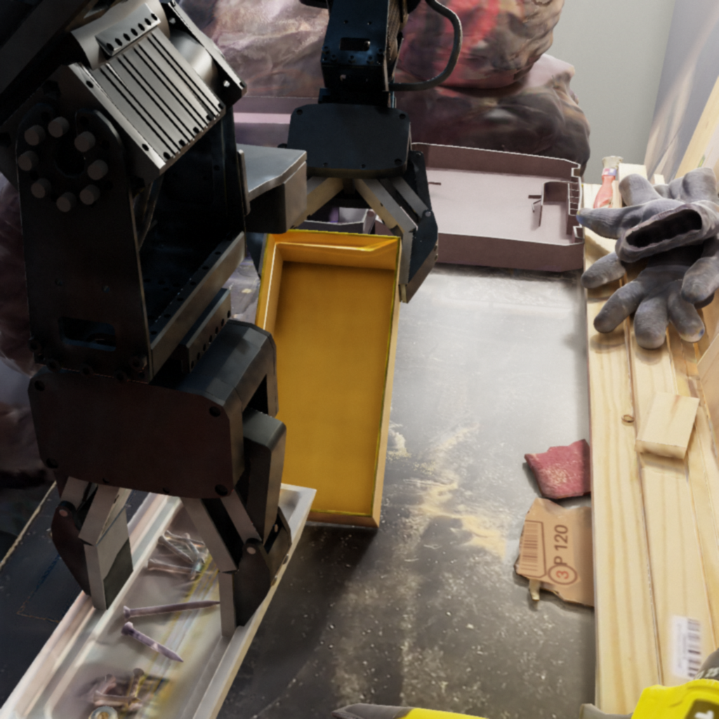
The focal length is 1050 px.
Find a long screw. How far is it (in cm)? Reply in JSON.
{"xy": [180, 606], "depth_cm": 46.2}
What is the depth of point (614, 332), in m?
0.821
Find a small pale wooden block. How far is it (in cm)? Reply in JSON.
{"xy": [675, 423], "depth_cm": 68.5}
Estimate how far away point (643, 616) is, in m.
0.557
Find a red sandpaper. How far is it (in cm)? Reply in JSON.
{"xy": [550, 466], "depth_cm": 70.2}
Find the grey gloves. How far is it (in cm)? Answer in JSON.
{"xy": [658, 229], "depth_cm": 86.5}
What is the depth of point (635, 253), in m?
0.862
